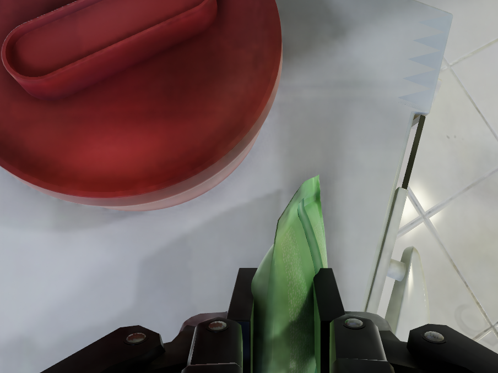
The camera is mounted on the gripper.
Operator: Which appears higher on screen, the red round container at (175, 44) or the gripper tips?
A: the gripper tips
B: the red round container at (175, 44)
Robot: B
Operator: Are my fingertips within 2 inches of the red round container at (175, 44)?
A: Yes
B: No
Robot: B
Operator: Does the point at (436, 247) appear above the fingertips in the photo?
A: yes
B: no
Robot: A
